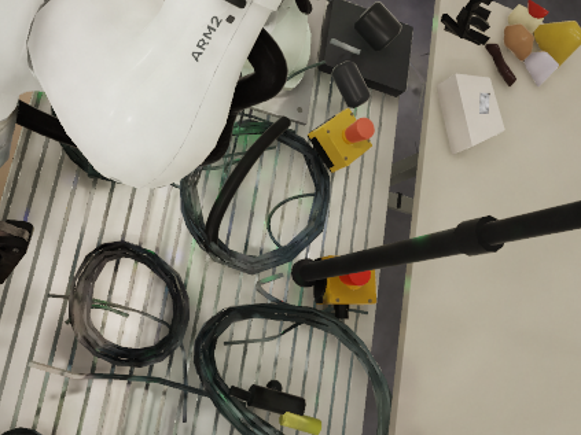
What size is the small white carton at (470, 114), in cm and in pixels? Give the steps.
Real span: about 11.7 cm
Edges: (459, 74), (479, 143)
Span in pixels = sqrt((479 - 459)^2 + (143 - 74)^2) = 72 px
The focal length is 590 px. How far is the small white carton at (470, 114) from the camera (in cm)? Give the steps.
Depth = focal length * real span / span in pixels = 590 * 11.7 / 72 = 95.9 cm
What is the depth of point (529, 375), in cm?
95.6
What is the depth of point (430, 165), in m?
0.964
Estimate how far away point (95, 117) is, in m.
0.314
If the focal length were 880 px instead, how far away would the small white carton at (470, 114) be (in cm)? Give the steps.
Depth = focal length * real span / span in pixels = 880 * 11.7 / 72 = 143.0 cm
